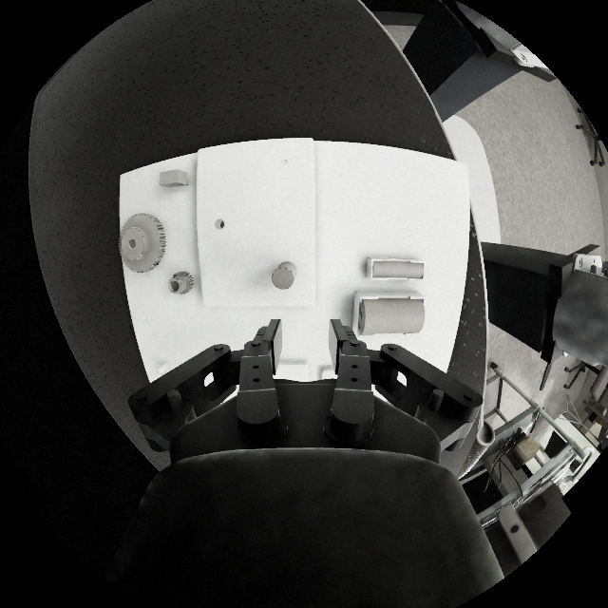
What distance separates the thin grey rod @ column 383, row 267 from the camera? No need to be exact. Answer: 20 cm.
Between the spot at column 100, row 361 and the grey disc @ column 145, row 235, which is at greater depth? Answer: The spot at column 100, row 361.
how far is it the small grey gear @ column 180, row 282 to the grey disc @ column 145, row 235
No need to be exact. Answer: 6 cm.
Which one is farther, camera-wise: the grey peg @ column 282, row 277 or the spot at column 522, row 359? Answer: The spot at column 522, row 359.
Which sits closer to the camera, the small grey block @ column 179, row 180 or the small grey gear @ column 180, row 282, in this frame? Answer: The small grey block.
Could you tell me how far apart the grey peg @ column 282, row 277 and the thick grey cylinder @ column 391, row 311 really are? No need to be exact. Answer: 10 cm.
